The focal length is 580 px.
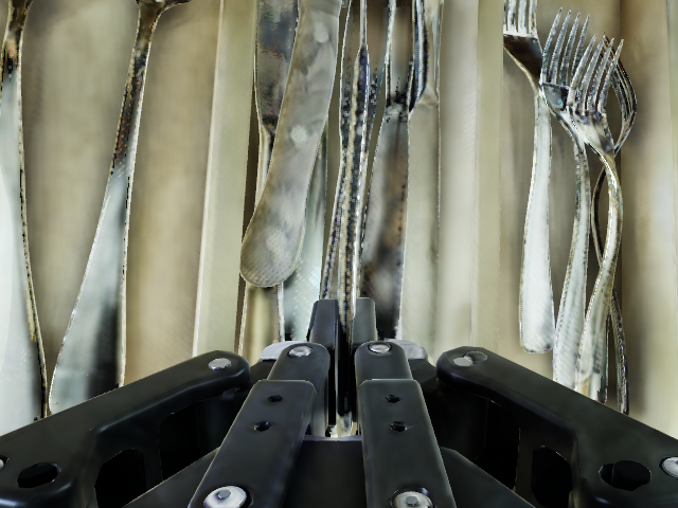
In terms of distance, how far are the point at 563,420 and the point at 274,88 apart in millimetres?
159

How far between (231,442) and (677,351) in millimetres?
206

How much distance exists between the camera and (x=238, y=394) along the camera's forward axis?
0.422ft

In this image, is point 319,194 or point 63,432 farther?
point 319,194

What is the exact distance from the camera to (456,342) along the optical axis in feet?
0.689

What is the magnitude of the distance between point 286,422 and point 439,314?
13.2 centimetres

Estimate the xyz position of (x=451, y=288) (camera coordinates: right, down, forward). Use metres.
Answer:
(0.042, 0.013, 0.216)

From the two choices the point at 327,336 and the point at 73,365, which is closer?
the point at 327,336

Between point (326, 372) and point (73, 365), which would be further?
point (73, 365)

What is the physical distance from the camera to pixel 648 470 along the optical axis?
89mm

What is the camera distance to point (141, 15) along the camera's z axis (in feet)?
0.639

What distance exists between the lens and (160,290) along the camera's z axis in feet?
0.662

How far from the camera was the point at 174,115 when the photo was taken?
20.9 cm

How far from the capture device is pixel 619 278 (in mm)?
260

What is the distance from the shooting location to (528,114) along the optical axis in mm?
254

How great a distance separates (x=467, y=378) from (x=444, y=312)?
0.097m

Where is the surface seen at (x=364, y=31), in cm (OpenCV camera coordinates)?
(0.8, -7.0, 18.2)
